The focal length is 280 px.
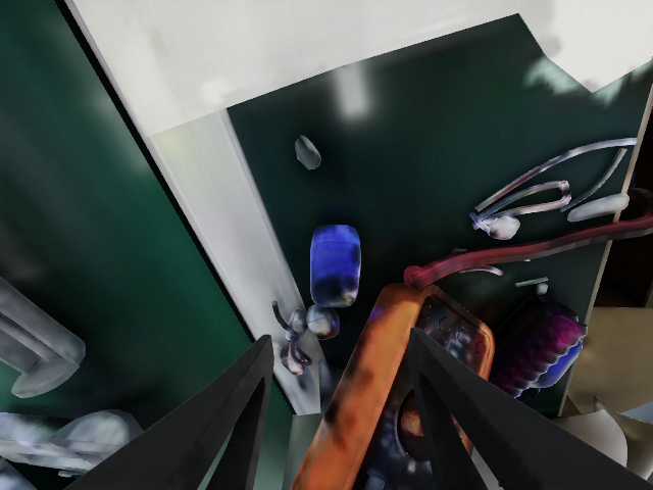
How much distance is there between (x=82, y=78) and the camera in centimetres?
17.1

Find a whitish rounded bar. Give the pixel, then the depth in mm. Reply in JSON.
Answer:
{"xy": [588, 209], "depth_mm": 168}

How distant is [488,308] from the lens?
0.215m

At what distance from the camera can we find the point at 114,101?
148 millimetres

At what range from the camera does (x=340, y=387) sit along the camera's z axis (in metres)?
0.174

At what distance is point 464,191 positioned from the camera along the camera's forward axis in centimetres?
16.8

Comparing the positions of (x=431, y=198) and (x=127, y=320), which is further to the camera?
(x=127, y=320)

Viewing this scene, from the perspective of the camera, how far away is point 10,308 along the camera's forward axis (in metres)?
0.228

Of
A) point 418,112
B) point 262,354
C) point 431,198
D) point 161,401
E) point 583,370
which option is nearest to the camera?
point 262,354

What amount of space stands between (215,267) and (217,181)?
65mm

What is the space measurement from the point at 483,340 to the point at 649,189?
0.741 metres

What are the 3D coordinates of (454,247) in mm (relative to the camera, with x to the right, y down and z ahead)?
(85, 2, 188)

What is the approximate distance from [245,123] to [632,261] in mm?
935

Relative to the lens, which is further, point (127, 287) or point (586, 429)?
point (586, 429)

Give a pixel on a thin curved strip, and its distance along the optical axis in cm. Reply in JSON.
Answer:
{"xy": [616, 142], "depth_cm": 14.8}

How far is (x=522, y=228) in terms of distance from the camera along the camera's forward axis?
180 mm

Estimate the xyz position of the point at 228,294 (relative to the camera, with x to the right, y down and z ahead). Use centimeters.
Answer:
(-7.5, 3.8, 21.5)

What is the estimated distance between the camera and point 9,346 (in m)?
0.267

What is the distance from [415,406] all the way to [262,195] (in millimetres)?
151
